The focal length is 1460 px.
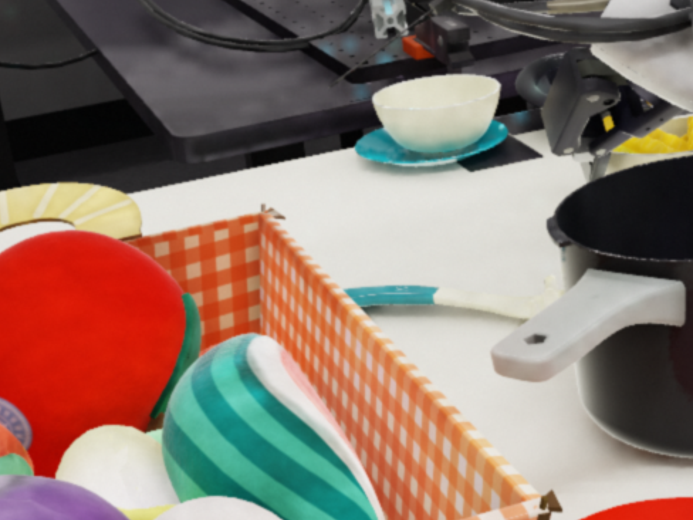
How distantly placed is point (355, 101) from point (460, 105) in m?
0.14

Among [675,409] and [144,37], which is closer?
[675,409]

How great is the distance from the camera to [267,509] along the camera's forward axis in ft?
1.23

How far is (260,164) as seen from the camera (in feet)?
6.87

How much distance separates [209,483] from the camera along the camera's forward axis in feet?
1.28

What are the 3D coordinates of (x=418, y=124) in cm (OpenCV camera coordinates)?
(4.5, -8.4, 90.5)

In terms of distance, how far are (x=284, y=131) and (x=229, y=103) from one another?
0.07 meters

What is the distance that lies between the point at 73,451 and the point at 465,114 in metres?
0.52

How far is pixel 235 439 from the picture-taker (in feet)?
1.27

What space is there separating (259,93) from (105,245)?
0.59m

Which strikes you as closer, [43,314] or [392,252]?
[43,314]

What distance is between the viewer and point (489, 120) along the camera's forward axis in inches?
36.31

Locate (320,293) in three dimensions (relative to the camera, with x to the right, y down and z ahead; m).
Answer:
(-0.009, 0.011, 0.480)

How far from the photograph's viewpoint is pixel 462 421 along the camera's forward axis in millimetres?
371

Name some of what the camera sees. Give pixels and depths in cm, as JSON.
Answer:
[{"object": "pasta server", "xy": [359, 296], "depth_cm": 70.2}, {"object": "empty cream bowl", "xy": [438, 121], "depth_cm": 90.1}]

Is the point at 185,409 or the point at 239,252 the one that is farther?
the point at 239,252

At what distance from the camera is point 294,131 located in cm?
101.3

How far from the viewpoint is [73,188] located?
0.57 metres
